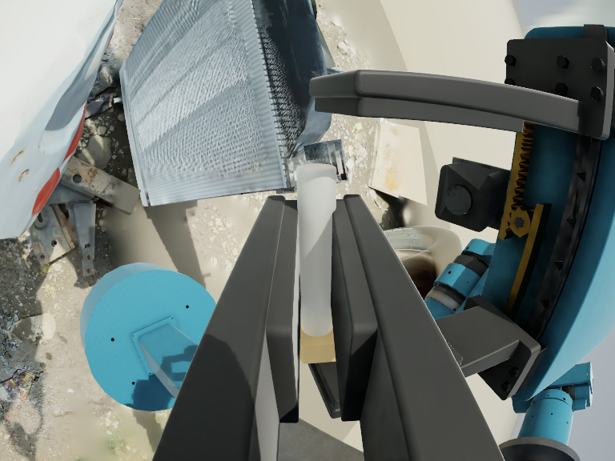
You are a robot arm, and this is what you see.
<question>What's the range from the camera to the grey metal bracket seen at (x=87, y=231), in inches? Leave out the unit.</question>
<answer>39.5</answer>
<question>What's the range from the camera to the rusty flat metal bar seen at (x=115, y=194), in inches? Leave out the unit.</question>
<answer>41.0</answer>
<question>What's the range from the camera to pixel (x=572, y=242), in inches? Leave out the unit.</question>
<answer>3.0</answer>
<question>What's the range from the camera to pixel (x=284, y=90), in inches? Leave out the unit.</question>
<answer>19.2</answer>
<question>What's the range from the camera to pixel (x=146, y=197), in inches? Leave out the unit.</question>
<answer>45.2</answer>
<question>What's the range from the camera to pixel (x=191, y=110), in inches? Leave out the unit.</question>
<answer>28.7</answer>
